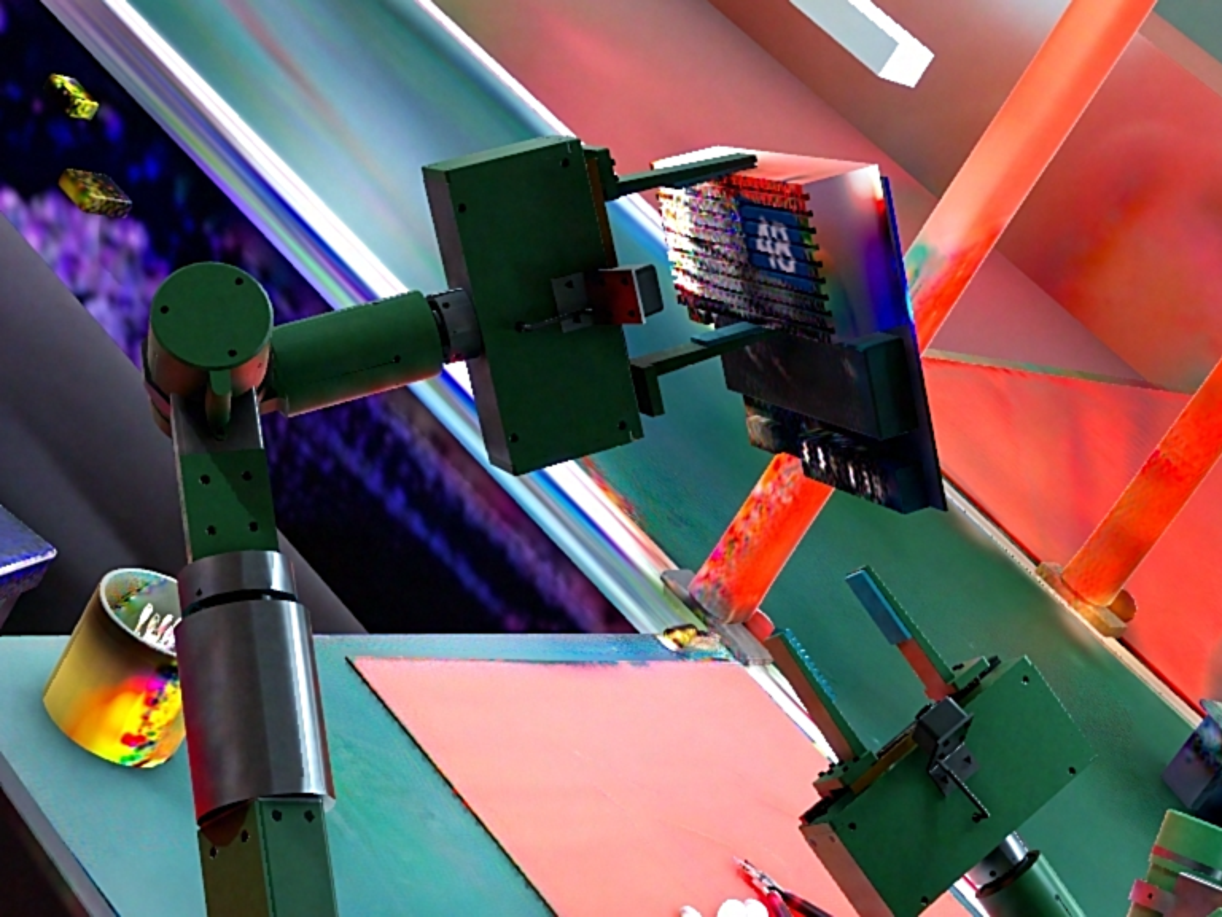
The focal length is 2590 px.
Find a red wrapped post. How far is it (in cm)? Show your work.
Pixel: (966, 233)
Edge pixels: (980, 140), (1037, 178)
Apparent span = √((1037 - 980)² + (178 - 140)²) = 69 px
True span ≈ 5.3 cm
Depth = focal length · true span / apparent span = 2590 · 5.3 / 69 = 198.9 cm
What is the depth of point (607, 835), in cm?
170.1
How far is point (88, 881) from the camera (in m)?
1.308
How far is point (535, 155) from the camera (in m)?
1.252
